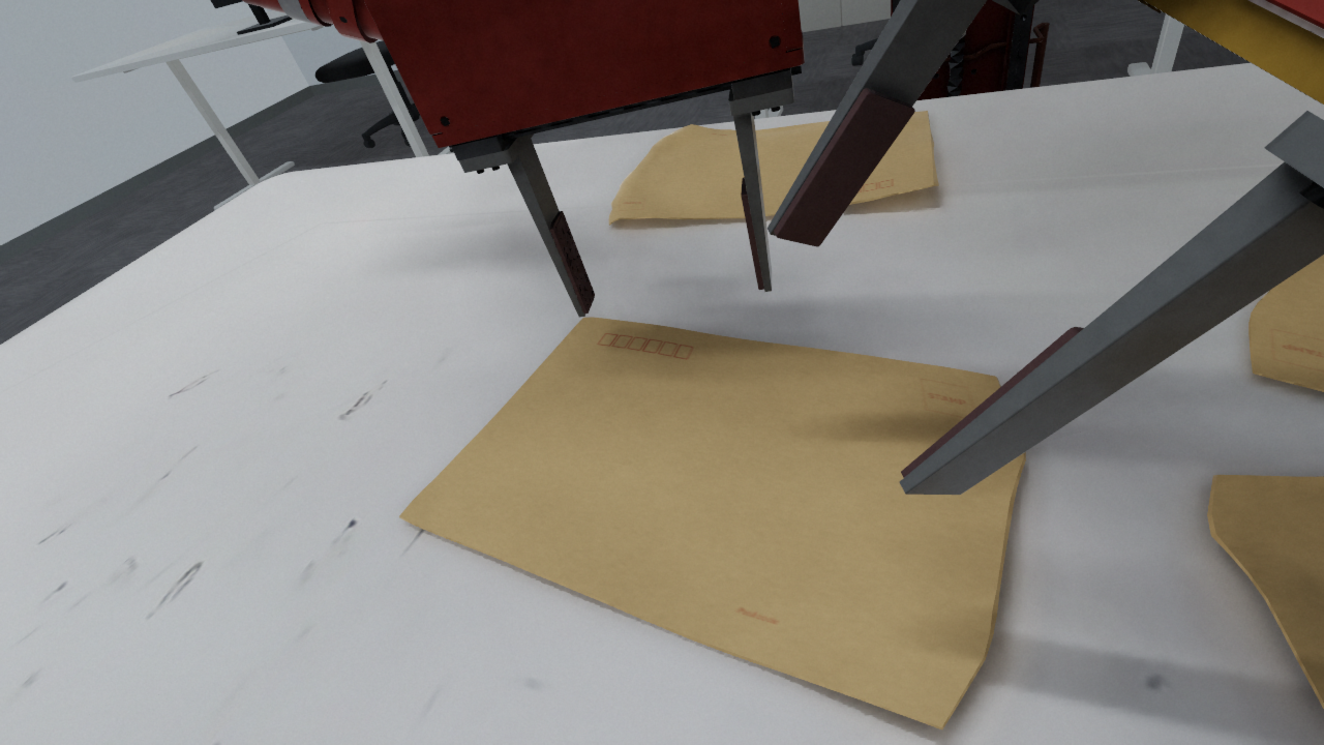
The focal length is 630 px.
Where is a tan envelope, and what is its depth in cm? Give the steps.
Pixel: (725, 436)
Edge pixels: (516, 392), (1003, 565)
Apparent span = sqrt((1003 - 516)^2 + (565 - 392)^2) = 517 px
Physical span: about 23.9 cm
Depth = focal length * physical span / apparent span = 630 * 23.9 / 517 = 29.1 cm
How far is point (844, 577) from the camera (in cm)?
21.9
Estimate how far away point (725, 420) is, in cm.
29.4
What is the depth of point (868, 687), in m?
0.188
